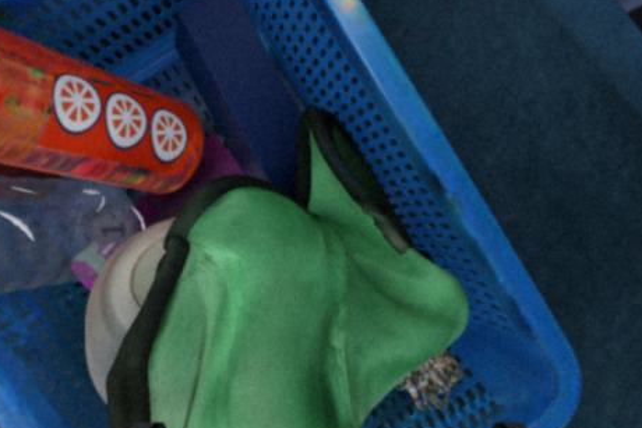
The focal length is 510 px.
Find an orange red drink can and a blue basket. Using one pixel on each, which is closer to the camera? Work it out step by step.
Orange red drink can: at (2, 119), depth ≈ 21.7 cm
Blue basket: at (538, 395), depth ≈ 28.6 cm
Depths: 21.7 < 28.6
Closer to the camera: orange red drink can
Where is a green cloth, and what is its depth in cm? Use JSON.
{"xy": [334, 322], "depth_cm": 23.8}
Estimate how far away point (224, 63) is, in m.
0.291
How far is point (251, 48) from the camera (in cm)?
29.7
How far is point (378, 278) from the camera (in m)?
0.289
